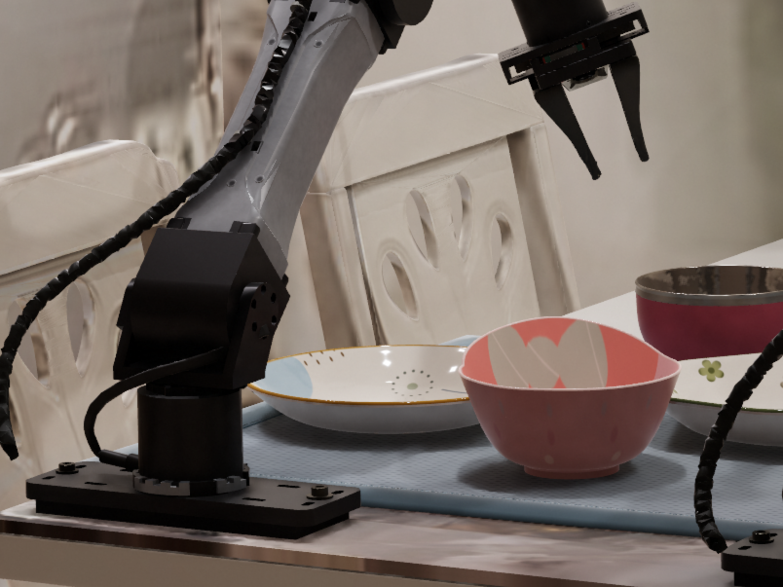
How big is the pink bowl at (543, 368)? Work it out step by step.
Physical span ≈ 13.4 cm
Edges: (461, 359), (656, 432)
Apparent span = √((656 - 461)² + (432 - 359)²) = 208 px
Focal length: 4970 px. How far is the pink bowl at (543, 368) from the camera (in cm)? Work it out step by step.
Distance from the camera = focal length · physical span / apparent span = 4970 · 13.4 / 208 = 320.2 cm
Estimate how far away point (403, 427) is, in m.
3.137
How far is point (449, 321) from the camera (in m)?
3.693
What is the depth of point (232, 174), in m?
2.986
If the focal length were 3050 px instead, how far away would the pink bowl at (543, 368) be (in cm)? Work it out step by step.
Distance from the camera = focal length · physical span / apparent span = 3050 · 13.4 / 208 = 196.5 cm
